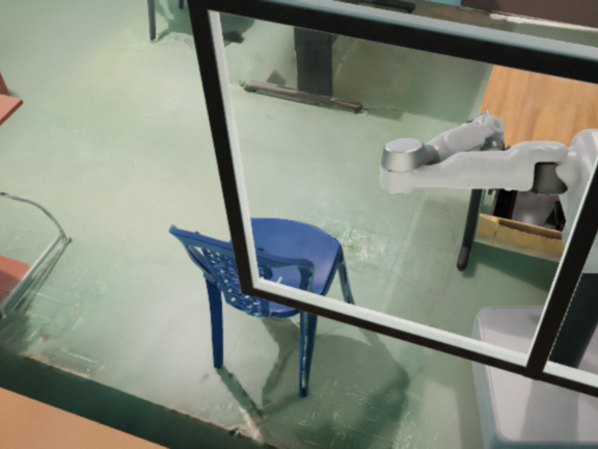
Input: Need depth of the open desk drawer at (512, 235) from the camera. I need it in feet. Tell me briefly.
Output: Roughly 7 feet.
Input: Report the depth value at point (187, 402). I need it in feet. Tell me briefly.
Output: Maybe 8 feet.
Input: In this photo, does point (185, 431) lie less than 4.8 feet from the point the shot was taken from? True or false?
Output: false
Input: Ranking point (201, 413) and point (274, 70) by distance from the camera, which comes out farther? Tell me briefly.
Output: point (274, 70)
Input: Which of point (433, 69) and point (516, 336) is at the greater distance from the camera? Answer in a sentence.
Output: Point (433, 69), it's more distant.
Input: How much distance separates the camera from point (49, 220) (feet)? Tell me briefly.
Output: Depth: 10 feet.
